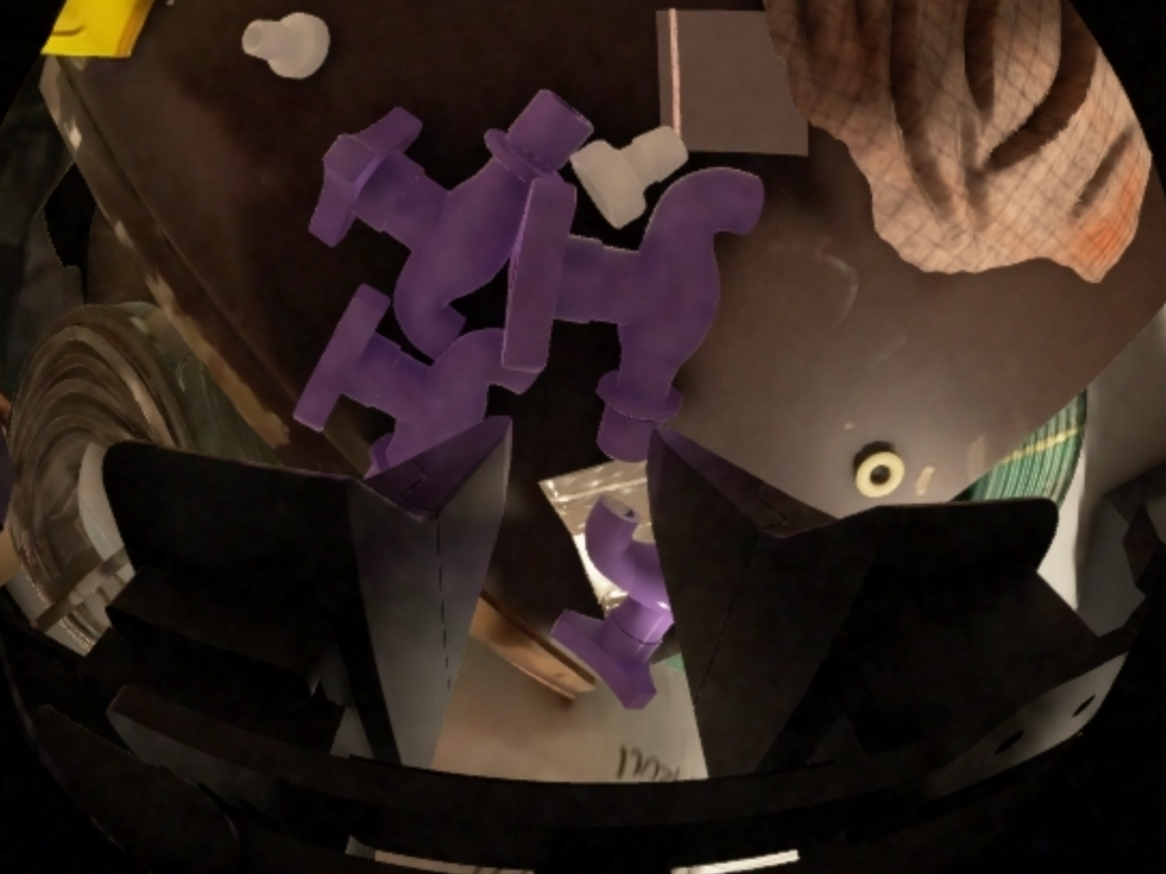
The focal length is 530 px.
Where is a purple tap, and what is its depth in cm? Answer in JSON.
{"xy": [669, 258], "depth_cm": 13.6}
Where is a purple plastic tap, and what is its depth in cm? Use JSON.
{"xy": [618, 560], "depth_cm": 17.7}
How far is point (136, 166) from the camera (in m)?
0.195
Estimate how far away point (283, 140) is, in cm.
17.4
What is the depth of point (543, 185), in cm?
12.3
